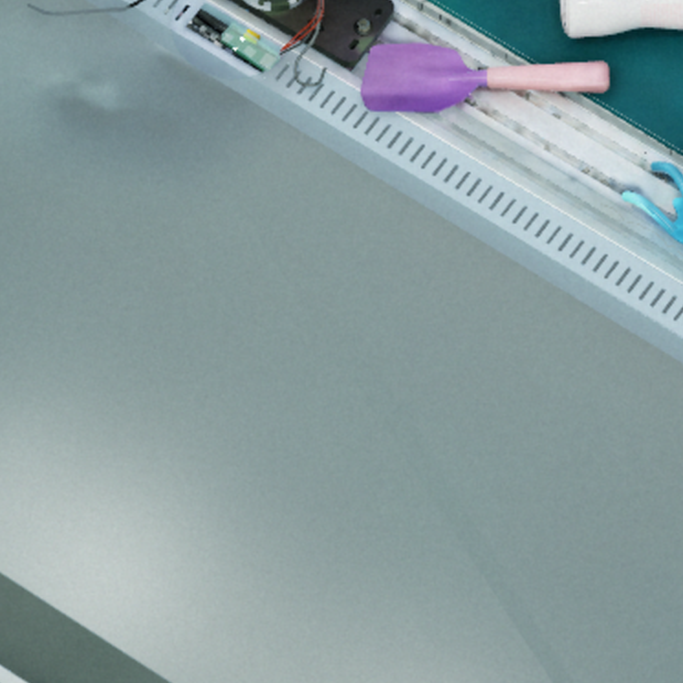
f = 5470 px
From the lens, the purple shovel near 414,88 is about 4.42 m away.
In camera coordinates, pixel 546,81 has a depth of 4.42 m.
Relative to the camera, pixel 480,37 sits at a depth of 4.47 m.
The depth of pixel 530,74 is 4.43 m.
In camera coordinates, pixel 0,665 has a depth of 4.21 m.
